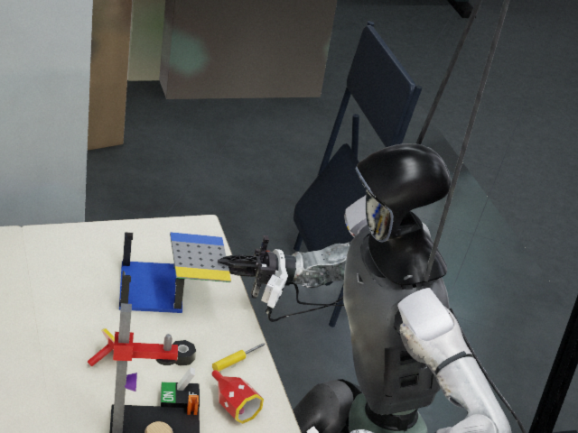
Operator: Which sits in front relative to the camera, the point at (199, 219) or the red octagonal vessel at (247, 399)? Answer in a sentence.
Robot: Of the two, the point at (199, 219) and the red octagonal vessel at (247, 399), the one nearest the camera is the red octagonal vessel at (247, 399).
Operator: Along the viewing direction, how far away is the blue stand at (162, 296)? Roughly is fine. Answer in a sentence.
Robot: The photo places the blue stand at (162, 296) at a depth of 7 ft.
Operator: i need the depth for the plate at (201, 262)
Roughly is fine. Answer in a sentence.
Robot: The depth of the plate at (201, 262) is 7 ft.
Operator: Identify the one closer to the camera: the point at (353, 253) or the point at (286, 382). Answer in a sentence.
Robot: Of the point at (286, 382) and the point at (353, 253), the one nearer the lens is the point at (353, 253).
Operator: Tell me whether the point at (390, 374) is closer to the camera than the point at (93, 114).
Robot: Yes
